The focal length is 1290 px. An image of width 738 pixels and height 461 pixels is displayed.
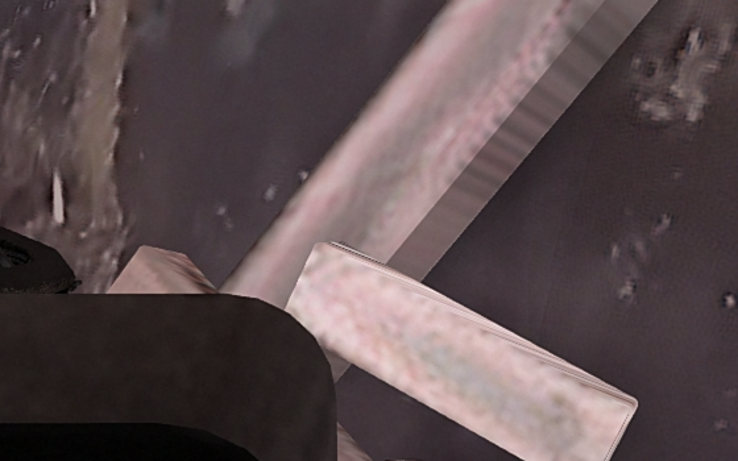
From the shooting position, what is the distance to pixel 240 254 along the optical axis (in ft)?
1.68

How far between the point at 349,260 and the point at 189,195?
0.445 ft

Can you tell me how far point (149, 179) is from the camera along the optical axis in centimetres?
54.5

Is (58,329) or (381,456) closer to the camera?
(58,329)

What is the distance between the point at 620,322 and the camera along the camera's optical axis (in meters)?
0.42

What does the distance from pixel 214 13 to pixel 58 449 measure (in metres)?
0.53

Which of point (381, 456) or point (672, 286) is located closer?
point (672, 286)

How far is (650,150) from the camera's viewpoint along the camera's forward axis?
427 millimetres

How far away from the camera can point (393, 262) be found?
44.1cm

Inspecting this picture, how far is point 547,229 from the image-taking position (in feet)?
1.45

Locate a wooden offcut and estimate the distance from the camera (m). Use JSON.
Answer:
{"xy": [415, 323], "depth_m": 0.408}

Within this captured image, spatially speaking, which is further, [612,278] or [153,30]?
[153,30]

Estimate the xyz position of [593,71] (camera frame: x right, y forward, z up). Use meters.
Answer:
(0.076, 0.438, 0.054)

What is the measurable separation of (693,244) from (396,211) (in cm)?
9.9

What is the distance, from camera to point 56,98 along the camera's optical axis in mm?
585

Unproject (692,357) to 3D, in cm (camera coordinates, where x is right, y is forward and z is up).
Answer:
(10.3, 40.6, -4.0)

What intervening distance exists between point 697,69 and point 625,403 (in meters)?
0.11

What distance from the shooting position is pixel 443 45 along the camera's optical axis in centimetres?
44.1
